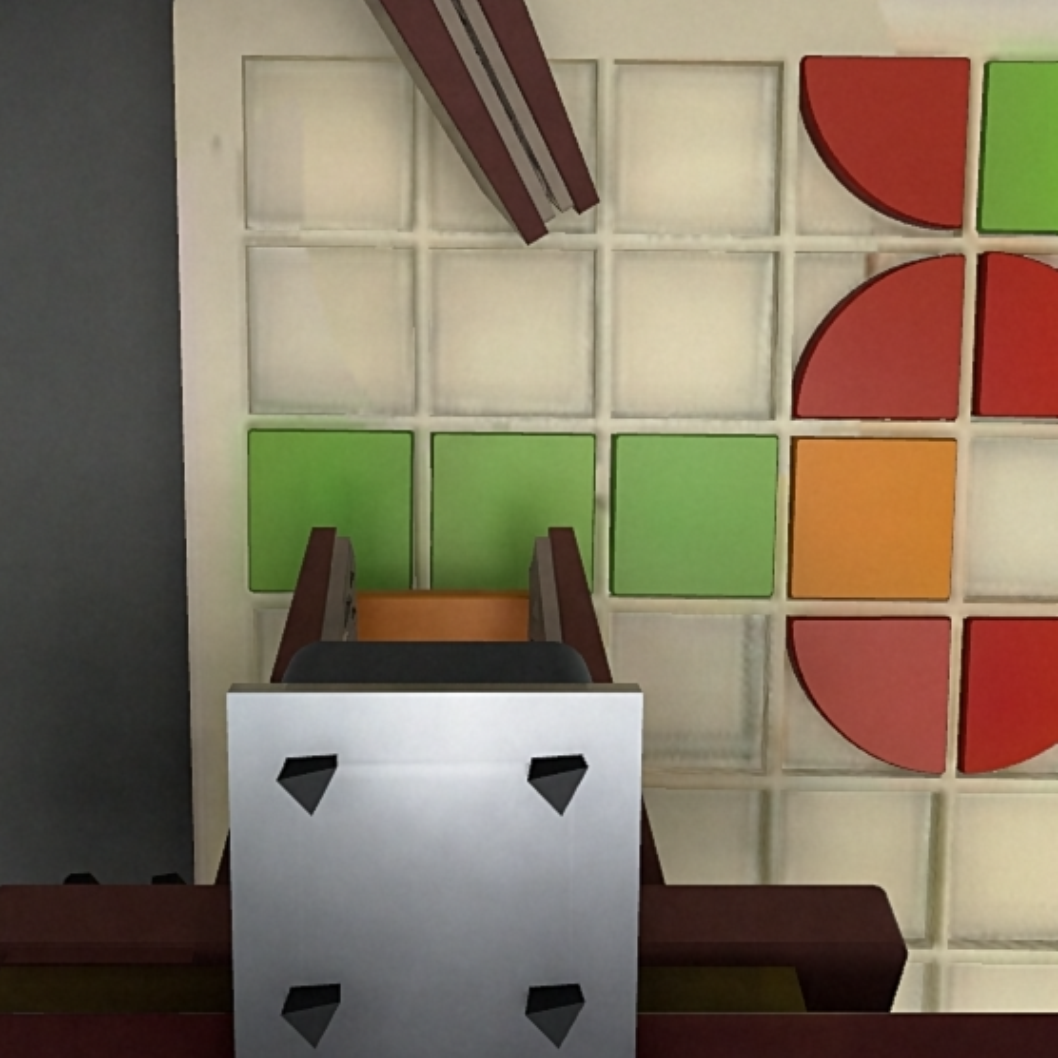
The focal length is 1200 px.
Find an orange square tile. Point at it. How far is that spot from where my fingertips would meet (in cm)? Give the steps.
Where the fingertips would meet: pixel (442, 596), depth ≈ 17.4 cm
Orange square tile: pixel (870, 497), depth ≈ 19.0 cm
Ahead = object depth − fingertip depth = 19.0 − 17.4 = 1.6 cm
Right of the fingertips ≈ 6.8 cm
Down from the fingertips ≈ -1.4 cm
Straight-line distance = √(ahead² + right² + down²) = √(1.6² + 6.8² + (-1.4)²) = 7.1 cm
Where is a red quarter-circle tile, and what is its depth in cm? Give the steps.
Location: (901, 307)
Edges: (812, 334), (962, 337)
Size in pixels = √((962 − 812)² + (337 − 334)²) = 150 px
Actual size ≈ 2.3 cm
Distance = focal length × actual size / size in pixels = 1200 × 2.3 / 150 = 18.4 cm
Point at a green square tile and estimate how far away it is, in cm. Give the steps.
Location: (699, 526)
Edges: (609, 513), (776, 516)
Size in pixels = √((776 − 609)² + (516 − 513)²) = 167 px
Actual size ≈ 2.6 cm
Distance = focal length × actual size / size in pixels = 1200 × 2.6 / 167 = 18.7 cm
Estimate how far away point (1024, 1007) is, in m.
0.20
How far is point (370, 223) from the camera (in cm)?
19.0
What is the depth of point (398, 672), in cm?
8.7
